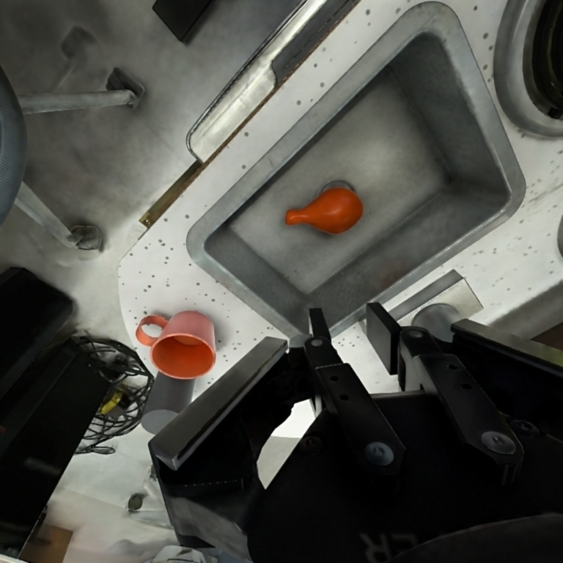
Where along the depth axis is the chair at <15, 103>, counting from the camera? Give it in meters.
0.308 m

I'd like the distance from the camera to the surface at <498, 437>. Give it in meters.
0.064 m

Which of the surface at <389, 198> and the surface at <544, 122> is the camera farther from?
the surface at <389, 198>

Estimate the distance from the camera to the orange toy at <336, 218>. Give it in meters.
0.292 m

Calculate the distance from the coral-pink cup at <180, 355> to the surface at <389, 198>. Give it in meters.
0.271 m

